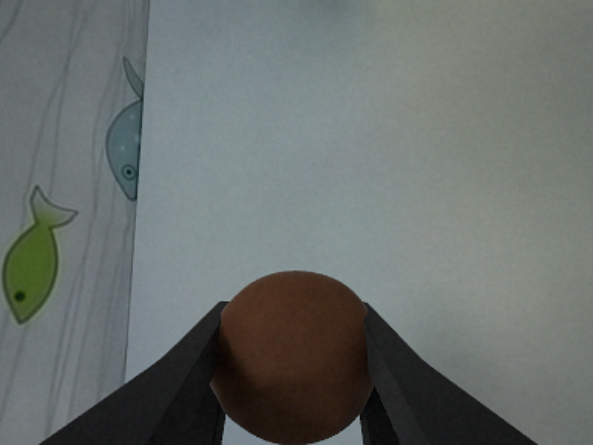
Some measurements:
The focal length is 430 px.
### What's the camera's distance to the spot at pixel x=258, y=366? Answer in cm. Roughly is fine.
9 cm

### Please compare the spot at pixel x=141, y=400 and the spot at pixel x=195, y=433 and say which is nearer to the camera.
the spot at pixel x=141, y=400

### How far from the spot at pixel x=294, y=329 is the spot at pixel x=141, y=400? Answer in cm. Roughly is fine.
3 cm

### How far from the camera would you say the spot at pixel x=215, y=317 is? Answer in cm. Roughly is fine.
10 cm

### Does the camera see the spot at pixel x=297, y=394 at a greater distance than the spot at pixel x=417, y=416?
yes

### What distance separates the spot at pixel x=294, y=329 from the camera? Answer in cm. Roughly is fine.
9 cm

